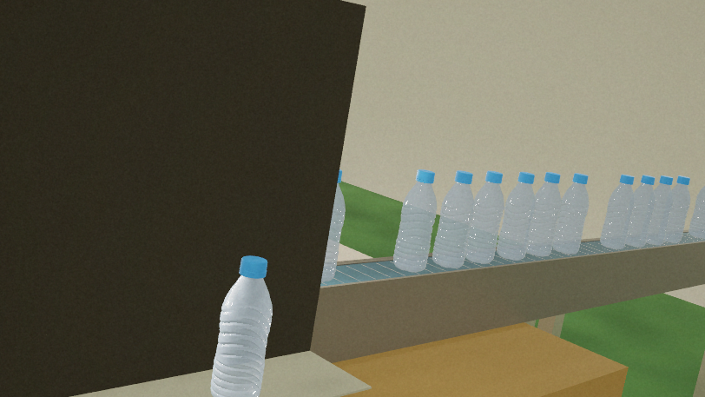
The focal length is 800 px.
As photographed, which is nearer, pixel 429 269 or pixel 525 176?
pixel 429 269

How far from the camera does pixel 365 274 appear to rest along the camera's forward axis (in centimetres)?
141.5

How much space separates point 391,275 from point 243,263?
19.30 inches

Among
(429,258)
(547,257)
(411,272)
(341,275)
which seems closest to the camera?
(341,275)

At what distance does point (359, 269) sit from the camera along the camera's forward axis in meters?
1.436

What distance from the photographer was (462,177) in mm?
1519

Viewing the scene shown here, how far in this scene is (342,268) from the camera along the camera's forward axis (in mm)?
1423

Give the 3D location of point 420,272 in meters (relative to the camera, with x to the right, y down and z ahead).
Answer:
(0.126, 0.137, 1.485)

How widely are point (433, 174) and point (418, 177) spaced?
27 mm

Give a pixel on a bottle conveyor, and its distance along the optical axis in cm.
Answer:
[345, 280], 135.8 cm

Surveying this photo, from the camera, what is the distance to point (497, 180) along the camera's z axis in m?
1.595

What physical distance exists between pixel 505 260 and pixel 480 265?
0.343ft

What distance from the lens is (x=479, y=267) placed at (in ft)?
5.239

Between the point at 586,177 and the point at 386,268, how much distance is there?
0.616 m

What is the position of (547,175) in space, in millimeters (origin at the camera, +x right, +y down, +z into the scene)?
(429, -50, 1756)

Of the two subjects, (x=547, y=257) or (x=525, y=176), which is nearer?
(x=525, y=176)

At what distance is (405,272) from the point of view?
1.468m

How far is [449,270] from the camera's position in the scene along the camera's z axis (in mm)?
1532
